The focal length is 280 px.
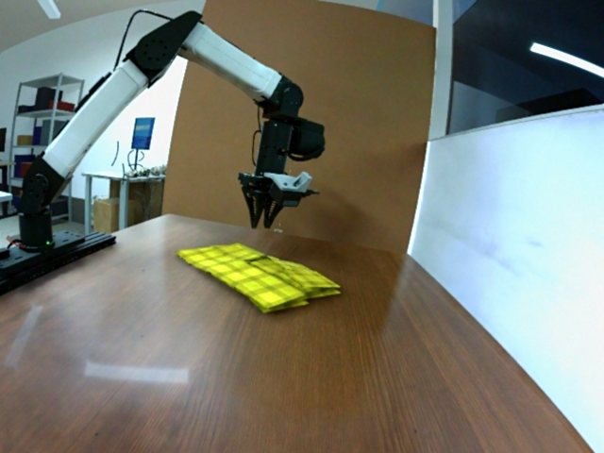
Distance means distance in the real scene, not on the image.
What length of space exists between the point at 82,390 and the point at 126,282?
232mm

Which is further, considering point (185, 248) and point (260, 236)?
point (260, 236)

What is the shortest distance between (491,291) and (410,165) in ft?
1.650

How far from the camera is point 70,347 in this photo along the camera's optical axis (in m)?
0.205

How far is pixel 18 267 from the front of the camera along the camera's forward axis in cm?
25.1

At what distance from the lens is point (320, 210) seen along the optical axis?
845mm

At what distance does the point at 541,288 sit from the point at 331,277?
38.8 centimetres

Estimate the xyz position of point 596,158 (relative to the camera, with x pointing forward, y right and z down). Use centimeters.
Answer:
(20.1, 36.4, -8.4)

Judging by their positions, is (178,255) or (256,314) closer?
(256,314)

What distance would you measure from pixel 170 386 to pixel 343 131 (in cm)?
77.4

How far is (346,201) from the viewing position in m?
0.837

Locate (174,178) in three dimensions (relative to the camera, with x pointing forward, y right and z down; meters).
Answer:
(0.849, -0.420, -0.156)

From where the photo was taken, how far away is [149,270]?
43.6 cm

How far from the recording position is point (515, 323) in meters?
0.325

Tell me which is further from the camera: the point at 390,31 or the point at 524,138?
the point at 390,31

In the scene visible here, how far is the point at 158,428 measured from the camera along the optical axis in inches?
6.26

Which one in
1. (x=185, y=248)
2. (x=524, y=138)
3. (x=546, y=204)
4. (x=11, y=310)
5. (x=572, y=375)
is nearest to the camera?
(x=572, y=375)

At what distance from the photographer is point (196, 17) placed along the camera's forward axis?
33.2 cm

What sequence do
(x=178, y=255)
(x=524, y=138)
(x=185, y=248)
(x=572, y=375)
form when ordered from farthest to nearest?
(x=185, y=248), (x=178, y=255), (x=524, y=138), (x=572, y=375)

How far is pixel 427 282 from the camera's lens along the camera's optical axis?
608 mm

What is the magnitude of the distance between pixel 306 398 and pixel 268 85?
46.6 cm

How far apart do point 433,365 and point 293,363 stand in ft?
0.579

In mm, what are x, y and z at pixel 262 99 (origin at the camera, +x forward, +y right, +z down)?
(472, -71, -231)
